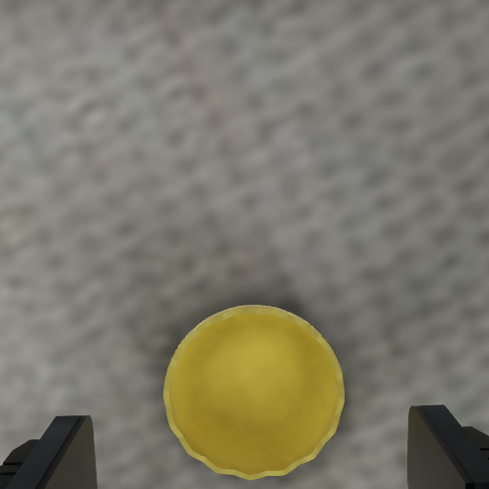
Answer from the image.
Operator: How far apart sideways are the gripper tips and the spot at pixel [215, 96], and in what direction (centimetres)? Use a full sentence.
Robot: To be in line with the spot at pixel [215, 96], the fingertips should slide 1 cm to the left.
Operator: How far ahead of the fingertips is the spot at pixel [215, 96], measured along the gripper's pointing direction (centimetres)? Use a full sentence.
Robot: The approach-axis offset between the TCP and the spot at pixel [215, 96] is 5 cm.
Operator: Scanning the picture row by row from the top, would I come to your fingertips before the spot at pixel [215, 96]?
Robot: No.
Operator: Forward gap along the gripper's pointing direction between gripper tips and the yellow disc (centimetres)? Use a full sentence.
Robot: Along the gripper's pointing direction, the yellow disc lies ahead of the fingertips by 5 cm.
